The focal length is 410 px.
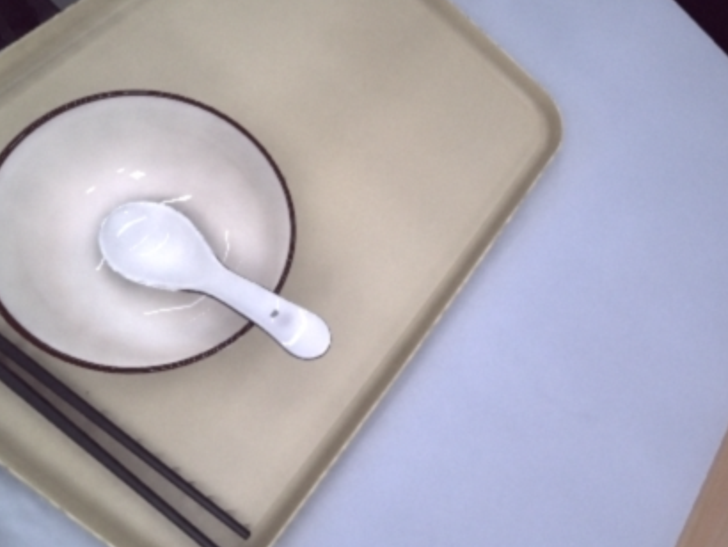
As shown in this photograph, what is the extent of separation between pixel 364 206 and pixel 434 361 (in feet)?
0.34

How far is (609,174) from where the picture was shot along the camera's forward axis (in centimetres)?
32.6

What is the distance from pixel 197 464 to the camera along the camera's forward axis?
203mm

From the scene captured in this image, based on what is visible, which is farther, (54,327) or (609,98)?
(609,98)

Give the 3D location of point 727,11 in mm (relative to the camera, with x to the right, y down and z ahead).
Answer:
(914, -657, 1108)

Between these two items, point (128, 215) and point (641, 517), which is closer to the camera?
point (128, 215)

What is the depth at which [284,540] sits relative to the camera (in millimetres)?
208

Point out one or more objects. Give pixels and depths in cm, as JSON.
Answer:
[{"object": "white ceramic spoon", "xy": [169, 258], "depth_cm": 20.3}, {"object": "black chopstick", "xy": [197, 496], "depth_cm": 19.6}]

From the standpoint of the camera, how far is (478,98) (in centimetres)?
30.5

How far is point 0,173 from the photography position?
0.15 metres

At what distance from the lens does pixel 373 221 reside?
261mm

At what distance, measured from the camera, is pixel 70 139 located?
0.17 meters

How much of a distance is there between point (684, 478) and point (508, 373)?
0.15 m

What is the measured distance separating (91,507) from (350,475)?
127 mm

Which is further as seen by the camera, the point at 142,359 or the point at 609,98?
the point at 609,98

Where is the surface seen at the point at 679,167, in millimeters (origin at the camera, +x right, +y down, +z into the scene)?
(255, -85, 348)

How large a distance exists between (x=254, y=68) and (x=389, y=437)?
240 mm

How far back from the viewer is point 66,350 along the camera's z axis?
148mm
